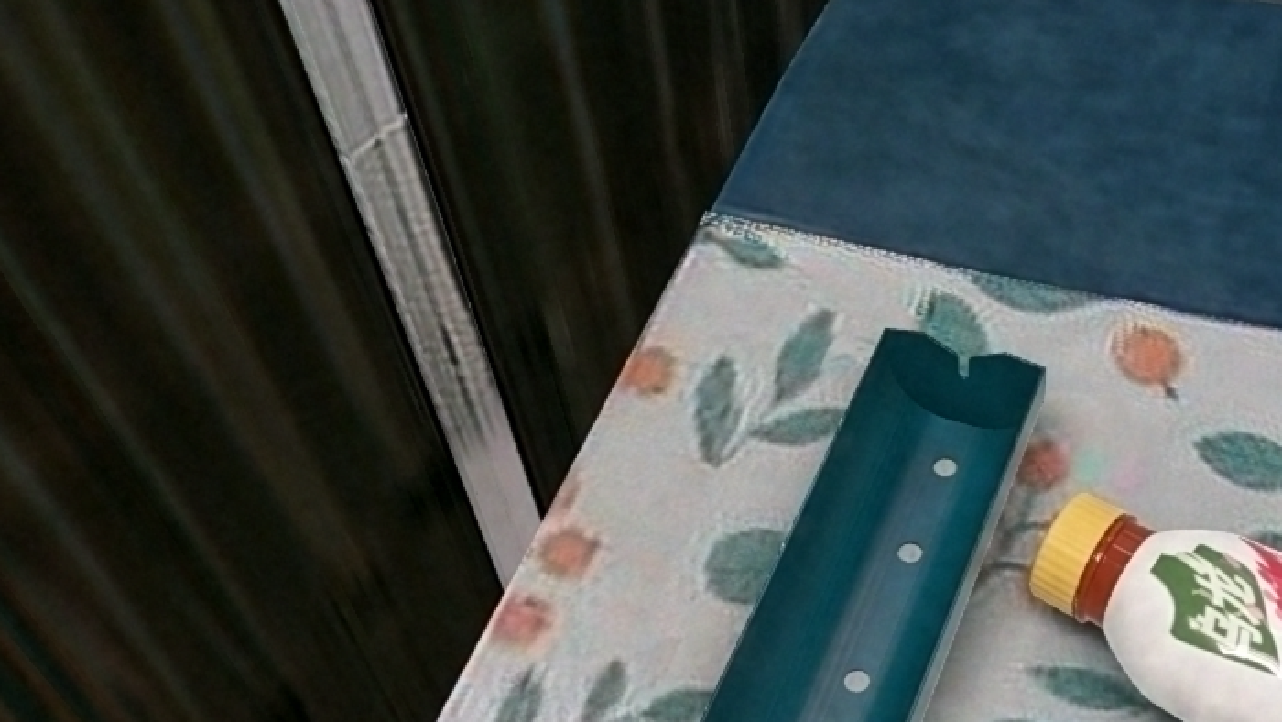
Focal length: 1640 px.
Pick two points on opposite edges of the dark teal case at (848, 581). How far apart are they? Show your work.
Real size ≈ 6.0 cm
Edge pixels: (778, 555), (959, 623)
Apparent size = √((959 − 778)² + (623 − 555)²) = 193 px
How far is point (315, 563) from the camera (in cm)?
102.8
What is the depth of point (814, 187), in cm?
67.6
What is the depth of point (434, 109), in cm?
89.7
